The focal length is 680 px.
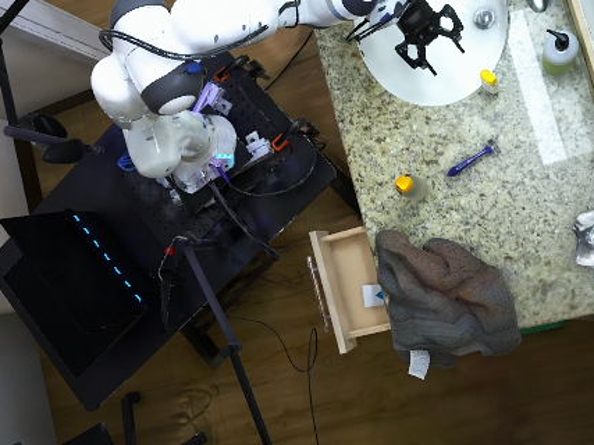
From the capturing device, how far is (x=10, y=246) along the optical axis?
81.63 inches

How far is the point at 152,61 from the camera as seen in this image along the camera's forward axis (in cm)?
112.7

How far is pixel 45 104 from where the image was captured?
278.0 centimetres

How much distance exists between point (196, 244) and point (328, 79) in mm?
528

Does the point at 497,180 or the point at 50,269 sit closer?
the point at 497,180

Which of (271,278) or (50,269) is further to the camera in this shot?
(271,278)

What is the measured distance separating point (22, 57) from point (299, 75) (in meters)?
0.973

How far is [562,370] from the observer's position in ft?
7.360

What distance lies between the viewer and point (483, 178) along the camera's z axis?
5.019 feet

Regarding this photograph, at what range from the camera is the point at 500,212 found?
1517 mm

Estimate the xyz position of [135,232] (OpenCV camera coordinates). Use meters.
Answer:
(-0.461, 0.030, 1.939)

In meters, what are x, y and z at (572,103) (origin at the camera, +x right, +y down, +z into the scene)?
(0.592, -0.256, 1.474)

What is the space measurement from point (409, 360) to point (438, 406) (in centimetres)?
87.3

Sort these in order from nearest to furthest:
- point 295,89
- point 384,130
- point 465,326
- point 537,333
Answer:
point 465,326 → point 384,130 → point 537,333 → point 295,89

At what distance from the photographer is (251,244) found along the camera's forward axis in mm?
1829

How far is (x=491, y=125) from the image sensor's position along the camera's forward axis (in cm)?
152.6

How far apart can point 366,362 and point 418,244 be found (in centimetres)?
98.8
